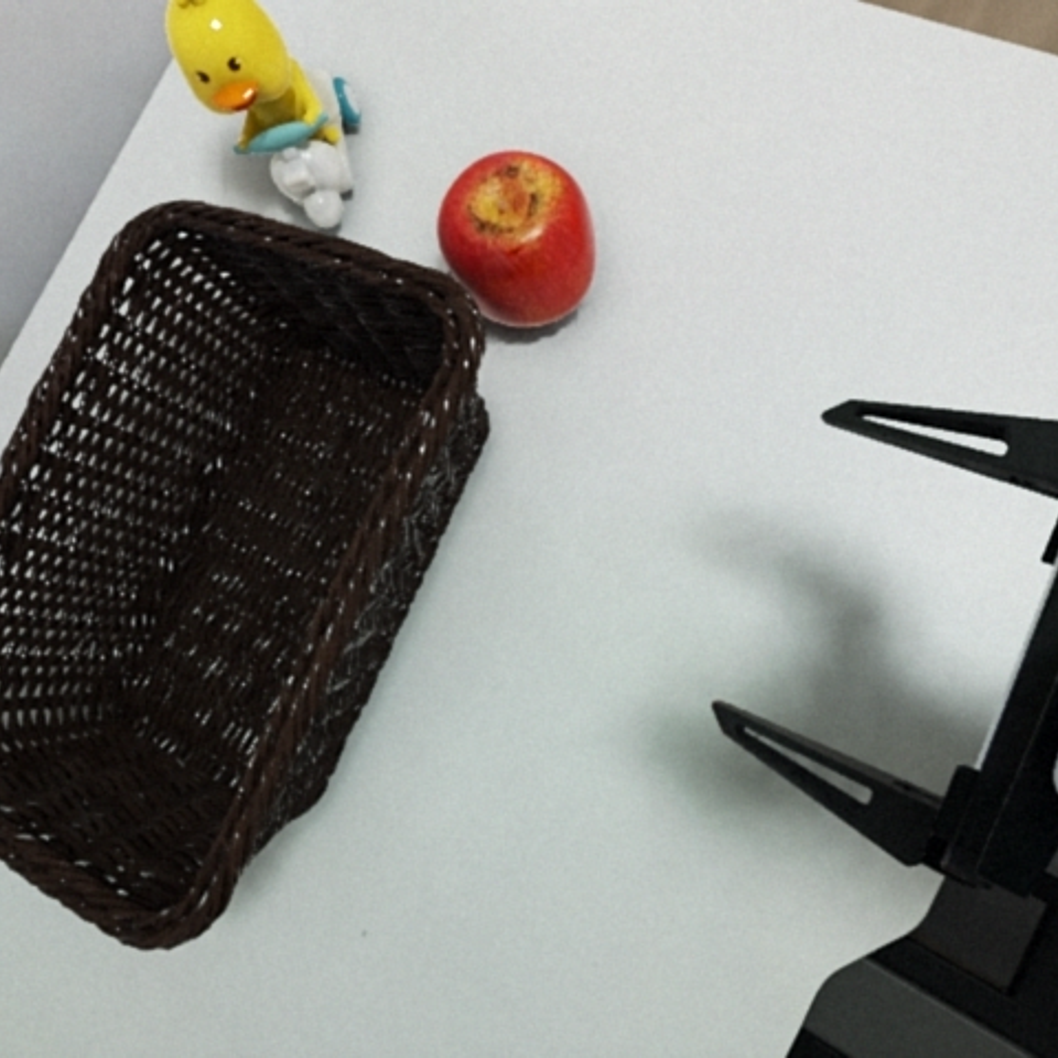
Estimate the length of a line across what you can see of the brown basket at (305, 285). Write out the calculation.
Actual size: about 29.6 cm
Edge pixels: (35, 885), (346, 240)
Size in the image = sqrt((346 - 35)^2 + (885 - 240)^2) = 716 px
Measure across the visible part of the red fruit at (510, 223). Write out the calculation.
Actual size: about 8.0 cm
Edge pixels: (466, 167), (575, 306)
Size in the image = sqrt((575 - 466)^2 + (306 - 167)^2) = 177 px
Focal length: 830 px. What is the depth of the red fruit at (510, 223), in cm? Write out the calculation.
Depth = focal length * actual size / size in the image = 830 * 8.0 / 177 = 37.5 cm
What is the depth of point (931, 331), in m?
0.399
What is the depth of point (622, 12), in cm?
46.4
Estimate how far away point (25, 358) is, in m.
0.514
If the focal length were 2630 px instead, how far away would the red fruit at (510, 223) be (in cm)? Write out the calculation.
Depth = focal length * actual size / size in the image = 2630 * 8.0 / 177 = 118.9 cm
